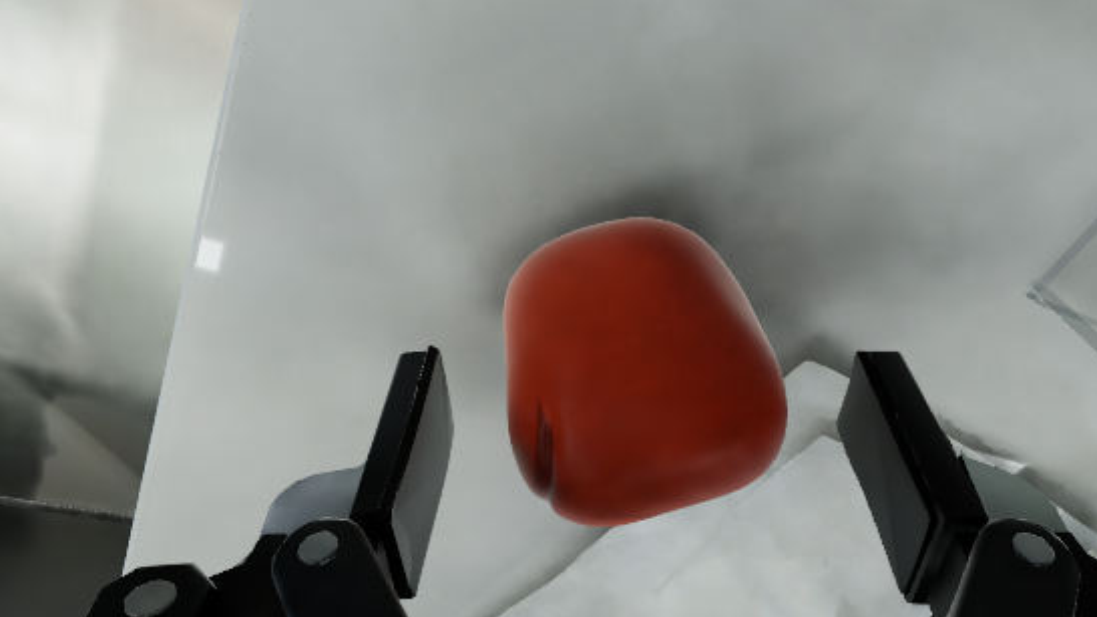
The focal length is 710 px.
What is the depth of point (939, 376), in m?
0.182
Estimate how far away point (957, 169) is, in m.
0.145
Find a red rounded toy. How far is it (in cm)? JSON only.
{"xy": [688, 390], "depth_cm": 10.3}
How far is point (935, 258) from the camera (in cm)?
15.8
